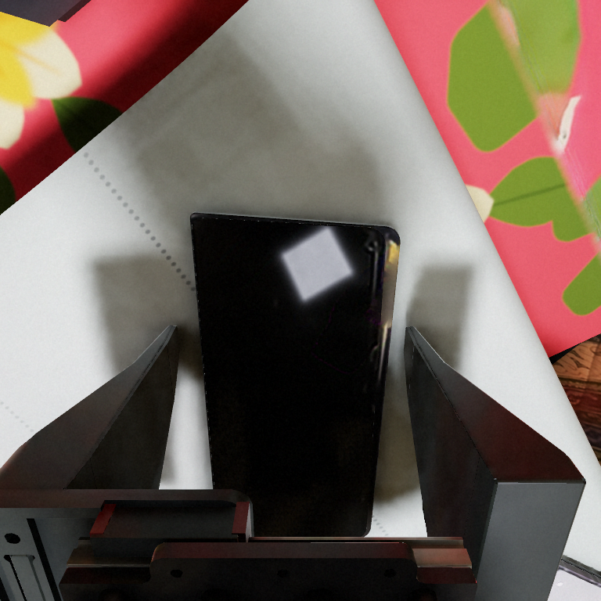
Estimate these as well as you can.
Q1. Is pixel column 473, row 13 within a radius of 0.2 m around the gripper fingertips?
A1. No

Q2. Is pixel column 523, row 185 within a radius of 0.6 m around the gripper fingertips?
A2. Yes

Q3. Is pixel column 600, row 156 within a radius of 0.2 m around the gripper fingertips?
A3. No

